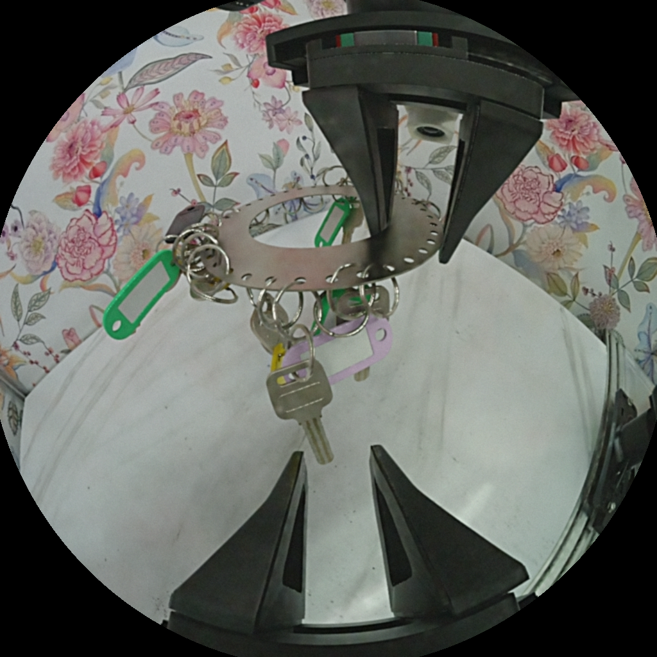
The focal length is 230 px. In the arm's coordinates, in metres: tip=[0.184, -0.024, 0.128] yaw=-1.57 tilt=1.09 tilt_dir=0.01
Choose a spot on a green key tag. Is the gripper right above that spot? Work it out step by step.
Green key tag: pixel (339, 215)
Where the gripper would land: (339, 476)
Gap right in the picture ≈ 0.014 m
Gap up in the picture ≈ 0.159 m
Picture right, in the arm's axes = (cos(yaw), sin(yaw)) = (cos(-1.57), sin(-1.57)) = (0.001, -1.000)
Picture up, in the arm's axes = (-sin(yaw), cos(yaw)) = (1.000, 0.001)
Move = gap right · picture right + gap up · picture up = 0.014 · (0.001, -1.000) + 0.159 · (1.000, 0.001) = (0.159, -0.014) m
New position = tip + move = (0.184, -0.024) + (0.159, -0.014) = (0.343, -0.038) m
Length of the move = √(0.159² + (-0.014)²) = 0.160 m
Lined up (within 0.02 m)? 0.160 ≥ 0.02, so no
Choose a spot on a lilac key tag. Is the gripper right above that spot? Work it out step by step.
Lilac key tag: pixel (330, 367)
Where the gripper would land: (339, 476)
Gap right in the picture ≈ -0.001 m
Gap up in the picture ≈ 0.032 m
Picture right, in the arm's axes = (cos(yaw), sin(yaw)) = (cos(-1.57), sin(-1.57)) = (0.001, -1.000)
Picture up, in the arm's axes = (-sin(yaw), cos(yaw)) = (1.000, 0.001)
Move = gap right · picture right + gap up · picture up = -0.001 · (0.001, -1.000) + 0.032 · (1.000, 0.001) = (0.032, 0.001) m
New position = tip + move = (0.184, -0.024) + (0.032, 0.001) = (0.216, -0.023) m
Length of the move = √(0.032² + 0.001²) = 0.032 m
Lined up (within 0.02 m)? 0.032 ≥ 0.02, so no
